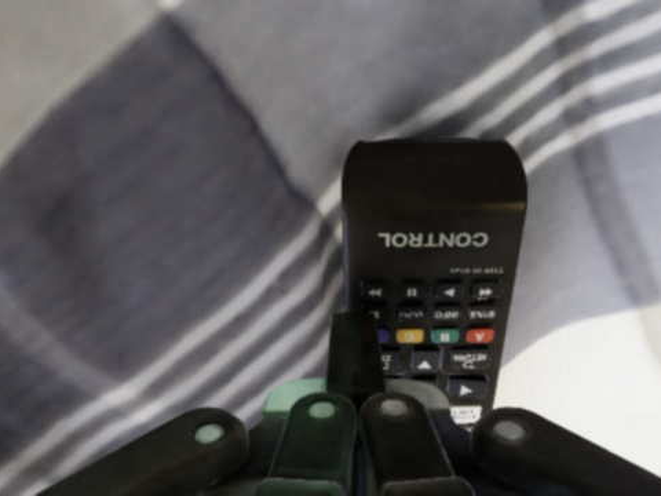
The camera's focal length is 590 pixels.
Of the point at <68, 73> and the point at <369, 274>, the lower depth value goes to the point at <68, 73>.
The Euclidean distance from the point at <68, 73> to the point at <48, 291> measures 5.0 centimetres.
The depth of the point at <138, 139> is 12.8 centimetres.
The range from the camera to the point at <265, 160> is 13.8 centimetres.
The distance between the lens and the point at <48, 291> is 13.7 centimetres.
The depth of the point at <277, 252> is 15.1 centimetres.
The 3D distance between the point at <369, 274> and the point at <265, 160> comes to 3.7 centimetres.
The point at <35, 156> lies at roughly 12.3 centimetres from the camera.
